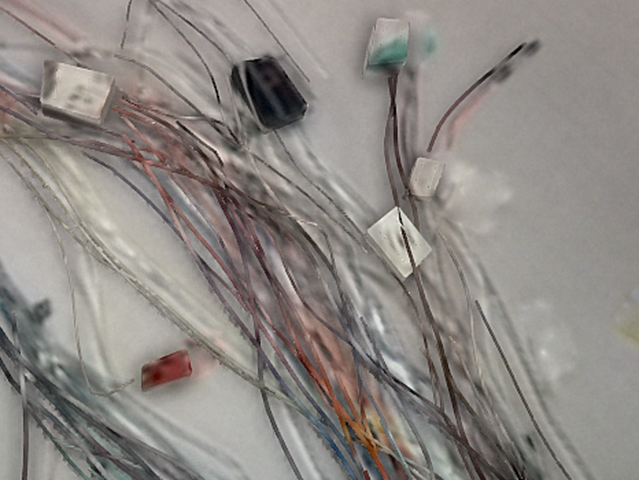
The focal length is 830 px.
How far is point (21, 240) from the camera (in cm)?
34.8
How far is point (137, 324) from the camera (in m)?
0.343
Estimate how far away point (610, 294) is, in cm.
39.1
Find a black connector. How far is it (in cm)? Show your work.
Pixel: (276, 106)
Edge pixels: (251, 59), (288, 124)
Size in the image = sqrt((288 - 251)**2 + (124 - 59)**2) = 75 px
Real size ~ 3.5 cm
Depth = focal length * real size / size in the image = 830 * 3.5 / 75 = 38.7 cm
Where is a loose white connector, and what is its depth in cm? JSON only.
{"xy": [391, 242], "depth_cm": 36.9}
